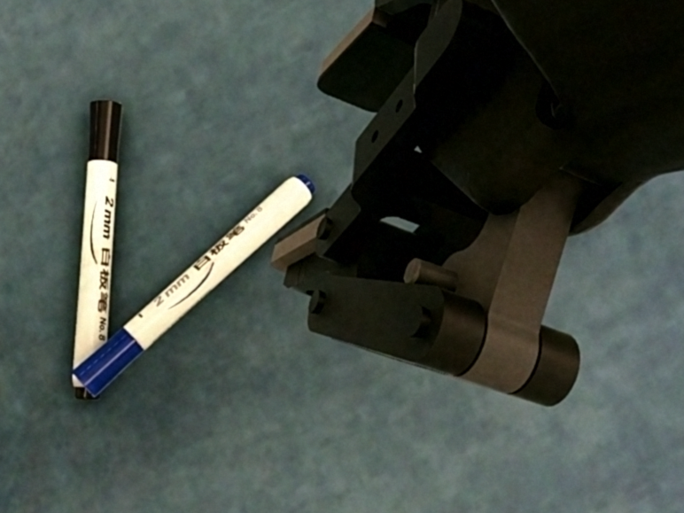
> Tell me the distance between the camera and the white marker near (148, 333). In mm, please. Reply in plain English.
The white marker near (148, 333) lies at roughly 399 mm from the camera.
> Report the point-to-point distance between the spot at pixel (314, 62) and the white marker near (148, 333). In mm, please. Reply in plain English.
The straight-line distance between the spot at pixel (314, 62) and the white marker near (148, 333) is 163 mm.
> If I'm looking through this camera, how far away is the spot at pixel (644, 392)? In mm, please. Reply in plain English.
The depth at the spot at pixel (644, 392) is 447 mm.
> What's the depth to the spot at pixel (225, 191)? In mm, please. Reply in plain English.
The camera is separated from the spot at pixel (225, 191) by 438 mm.
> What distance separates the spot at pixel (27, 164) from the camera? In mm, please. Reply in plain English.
The camera sees the spot at pixel (27, 164) at a depth of 429 mm.
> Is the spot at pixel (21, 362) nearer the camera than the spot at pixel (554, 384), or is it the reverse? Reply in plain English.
Between the spot at pixel (21, 362) and the spot at pixel (554, 384), the one closer to the camera is the spot at pixel (554, 384).
